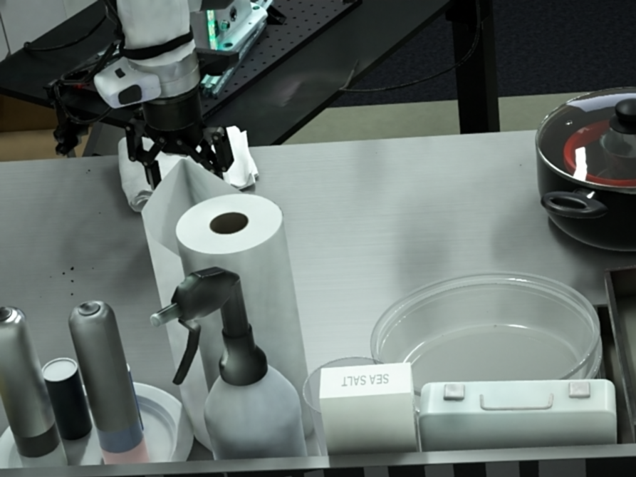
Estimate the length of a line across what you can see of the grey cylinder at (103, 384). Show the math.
True size ≈ 4.9 cm
Opposite edges: (85, 389), (130, 378)
Size in pixels = √((130 - 85)² + (389 - 378)²) = 46 px
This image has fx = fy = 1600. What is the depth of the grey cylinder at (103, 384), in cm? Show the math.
Depth = focal length · true size / size in pixels = 1600 · 4.9 / 46 = 170.4 cm
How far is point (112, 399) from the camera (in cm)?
172.2
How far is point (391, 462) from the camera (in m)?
1.620
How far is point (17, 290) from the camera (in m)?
2.110
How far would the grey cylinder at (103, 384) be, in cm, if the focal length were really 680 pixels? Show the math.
Depth = focal length · true size / size in pixels = 680 · 4.9 / 46 = 72.4 cm
